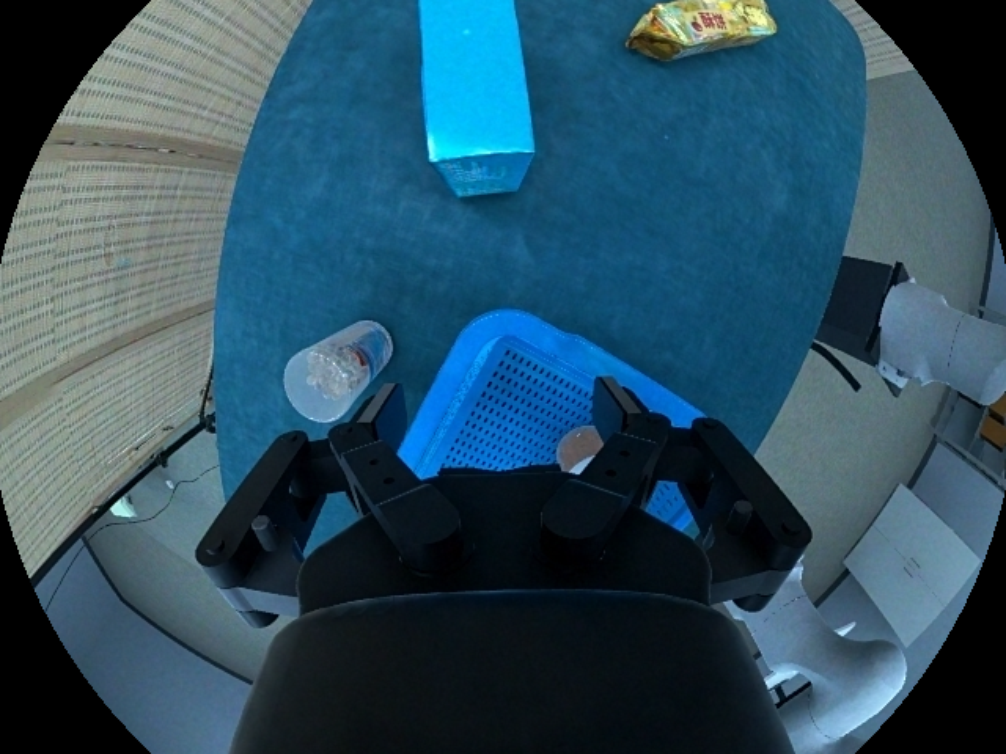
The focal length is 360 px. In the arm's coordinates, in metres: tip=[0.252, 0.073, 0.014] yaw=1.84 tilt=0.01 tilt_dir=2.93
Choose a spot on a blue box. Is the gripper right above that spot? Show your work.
Blue box: pixel (480, 132)
Going straight down, the gripper lands at: (496, 337)
Error right in the image ≈ -0.005 m
Error up in the image ≈ 0.125 m
Image right, in the arm's axes = (cos(yaw), sin(yaw)) = (cos(1.84), sin(1.84)) = (-0.266, 0.964)
Image up, in the arm's axes = (-sin(yaw), cos(yaw)) = (-0.964, -0.266)
Move = error right × image right + error up × image up = -0.005 × (-0.266, 0.964) + 0.125 × (-0.964, -0.266) = (-0.119, -0.038) m
New position = tip + move = (0.252, 0.073) + (-0.119, -0.038) = (0.133, 0.035) m
Length of the move = √((-0.119)² + (-0.038)²) = 0.125 m
Lined up (within 0.02 m)? 0.125 ≥ 0.02, so no
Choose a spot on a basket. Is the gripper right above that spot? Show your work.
Basket: pixel (447, 396)
Going straight down, the gripper lands at: (496, 337)
Error right in the image ≈ -0.035 m
Error up in the image ≈ -0.034 m
Image right, in the arm's axes = (cos(yaw), sin(yaw)) = (cos(1.84), sin(1.84)) = (-0.266, 0.964)
Image up, in the arm's axes = (-sin(yaw), cos(yaw)) = (-0.964, -0.266)
Move = error right × image right + error up × image up = -0.035 × (-0.266, 0.964) + (-0.034) × (-0.964, -0.266) = (0.042, -0.025) m
New position = tip + move = (0.252, 0.073) + (0.042, -0.025) = (0.294, 0.048) m
Length of the move = √(0.042² + (-0.025)²) = 0.049 m
Lined up (within 0.02 m)? 0.049 ≥ 0.02, so no
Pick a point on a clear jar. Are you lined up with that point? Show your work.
Clear jar: pixel (374, 351)
Going straight down, the gripper lands at: (496, 337)
Error right in the image ≈ -0.102 m
Error up in the image ≈ -0.015 m
Image right, in the arm's axes = (cos(yaw), sin(yaw)) = (cos(1.84), sin(1.84)) = (-0.266, 0.964)
Image up, in the arm's axes = (-sin(yaw), cos(yaw)) = (-0.964, -0.266)
Move = error right × image right + error up × image up = -0.102 × (-0.266, 0.964) + (-0.015) × (-0.964, -0.266) = (0.042, -0.094) m
New position = tip + move = (0.252, 0.073) + (0.042, -0.094) = (0.294, -0.021) m
Length of the move = √(0.042² + (-0.094)²) = 0.103 m
Lined up (within 0.02 m)? 0.103 ≥ 0.02, so no
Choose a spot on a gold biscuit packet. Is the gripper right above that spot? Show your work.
Gold biscuit packet: pixel (660, 33)
Going straight down, the gripper lands at: (496, 337)
Error right in the image ≈ 0.149 m
Error up in the image ≈ 0.270 m
Image right, in the arm's axes = (cos(yaw), sin(yaw)) = (cos(1.84), sin(1.84)) = (-0.266, 0.964)
Image up, in the arm's axes = (-sin(yaw), cos(yaw)) = (-0.964, -0.266)
Move = error right × image right + error up × image up = 0.149 × (-0.266, 0.964) + 0.270 × (-0.964, -0.266) = (-0.300, 0.072) m
New position = tip + move = (0.252, 0.073) + (-0.300, 0.072) = (-0.048, 0.145) m
Length of the move = √((-0.300)² + 0.072²) = 0.309 m
Lined up (within 0.02 m)? 0.309 ≥ 0.02, so no
